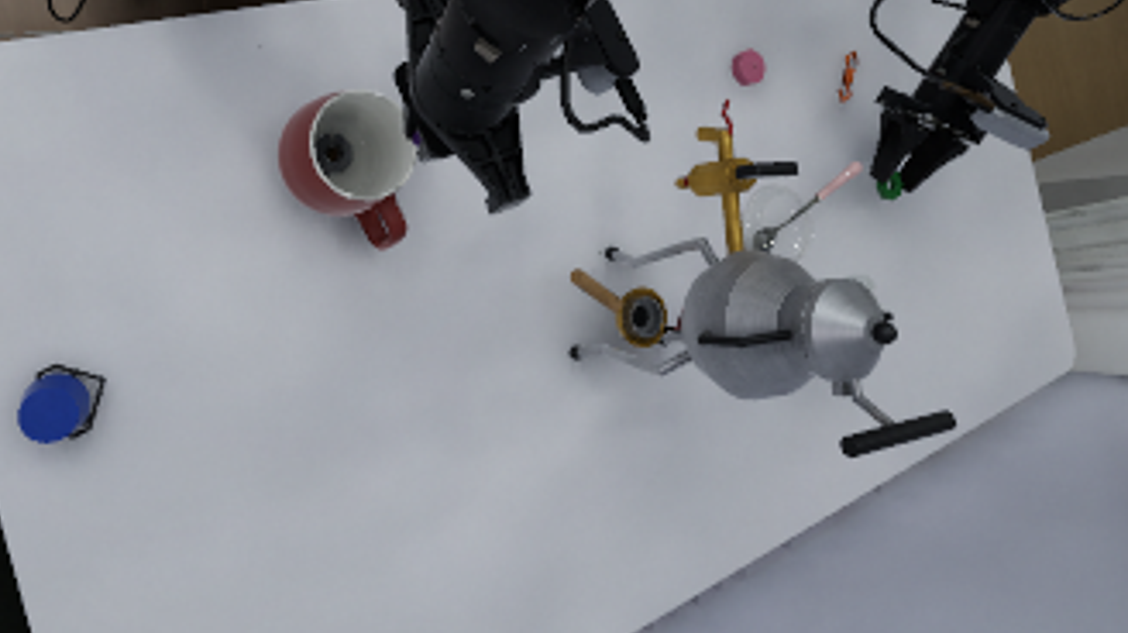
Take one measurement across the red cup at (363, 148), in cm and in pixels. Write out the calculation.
Actual size ≈ 9.7 cm
Edge pixels: (325, 213), (392, 99)
Size in the image = sqrt((392 - 325)^2 + (213 - 99)^2) = 132 px
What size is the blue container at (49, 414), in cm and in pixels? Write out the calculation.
Actual size ≈ 5.1 cm
Edge pixels: (48, 443), (69, 368)
Size in the image = sqrt((69 - 48)^2 + (443 - 368)^2) = 78 px
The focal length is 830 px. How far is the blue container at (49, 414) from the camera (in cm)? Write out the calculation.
Distance from the camera = focal length * actual size / size in the image = 830 * 5.1 / 78 = 54.3 cm
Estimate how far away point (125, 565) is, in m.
0.58
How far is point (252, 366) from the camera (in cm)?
63.1
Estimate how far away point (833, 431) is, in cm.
89.0
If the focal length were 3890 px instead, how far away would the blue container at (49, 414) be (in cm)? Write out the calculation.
Distance from the camera = focal length * actual size / size in the image = 3890 * 5.1 / 78 = 254.3 cm
